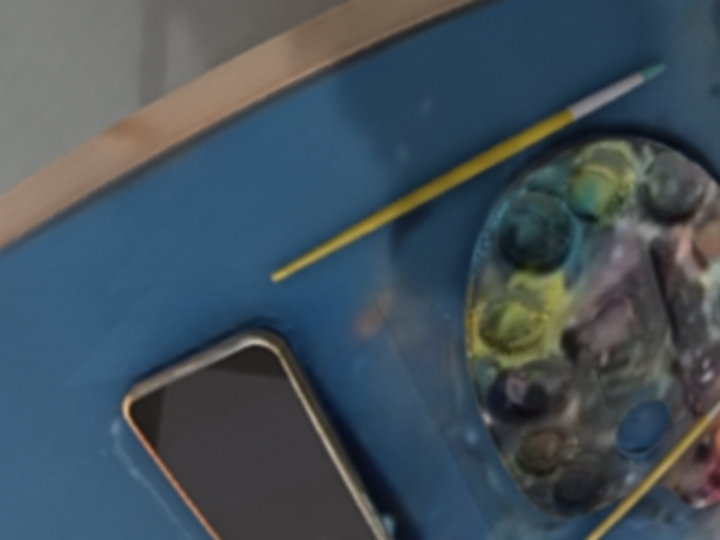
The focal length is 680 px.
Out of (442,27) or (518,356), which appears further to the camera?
(518,356)

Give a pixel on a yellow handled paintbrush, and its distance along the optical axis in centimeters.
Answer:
[603, 96], 23.5 centimeters

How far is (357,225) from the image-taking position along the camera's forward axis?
248mm

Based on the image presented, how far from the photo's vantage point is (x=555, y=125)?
23.8cm

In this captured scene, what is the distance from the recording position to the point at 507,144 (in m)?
0.240

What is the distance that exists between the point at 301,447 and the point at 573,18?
0.198m

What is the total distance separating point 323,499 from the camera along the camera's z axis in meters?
0.281

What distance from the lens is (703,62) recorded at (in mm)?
238

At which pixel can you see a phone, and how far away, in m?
(323, 532), 0.288 m

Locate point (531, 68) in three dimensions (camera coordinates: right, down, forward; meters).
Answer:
(0.063, -0.074, 0.236)

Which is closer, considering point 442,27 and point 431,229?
point 442,27

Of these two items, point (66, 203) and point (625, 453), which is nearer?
point (66, 203)

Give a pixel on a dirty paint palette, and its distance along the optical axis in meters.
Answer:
(564, 314), 0.261 meters

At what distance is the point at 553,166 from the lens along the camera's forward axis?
9.43 inches

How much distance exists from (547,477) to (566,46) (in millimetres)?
186

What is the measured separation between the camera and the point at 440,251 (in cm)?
25.8

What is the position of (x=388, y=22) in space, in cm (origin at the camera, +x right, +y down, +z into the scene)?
(1.0, -8.7, 22.9)

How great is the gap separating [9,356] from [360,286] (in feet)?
0.497

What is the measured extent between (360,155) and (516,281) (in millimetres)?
76

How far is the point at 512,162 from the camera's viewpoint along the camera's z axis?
0.248 metres
